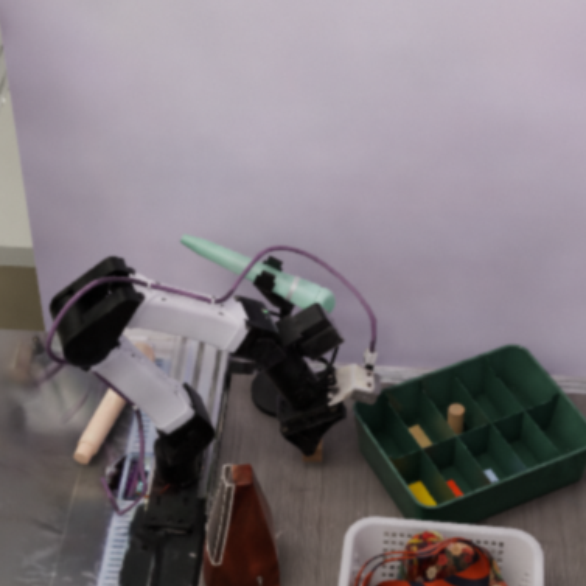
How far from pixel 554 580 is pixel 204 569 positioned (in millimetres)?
488

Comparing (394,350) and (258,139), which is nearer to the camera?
(258,139)

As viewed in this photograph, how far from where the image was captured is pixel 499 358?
7.740ft

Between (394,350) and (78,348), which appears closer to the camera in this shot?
(78,348)

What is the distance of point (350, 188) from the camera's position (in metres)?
2.269

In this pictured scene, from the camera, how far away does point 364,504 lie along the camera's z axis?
2.228 m

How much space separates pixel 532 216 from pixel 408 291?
244 millimetres

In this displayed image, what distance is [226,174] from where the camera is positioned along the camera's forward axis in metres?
2.269

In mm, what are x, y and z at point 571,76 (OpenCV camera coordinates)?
(391, -304, 2104)

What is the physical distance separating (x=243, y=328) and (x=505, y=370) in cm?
52.6

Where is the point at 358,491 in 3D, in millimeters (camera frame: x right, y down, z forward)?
(97, 293, 2245)

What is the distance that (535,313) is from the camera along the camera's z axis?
7.907 feet

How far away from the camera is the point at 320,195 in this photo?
7.483 ft

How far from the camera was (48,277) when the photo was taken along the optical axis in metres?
2.436

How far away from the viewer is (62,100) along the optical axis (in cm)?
219.9

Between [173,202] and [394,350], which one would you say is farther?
[394,350]

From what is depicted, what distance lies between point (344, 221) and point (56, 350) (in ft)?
1.716
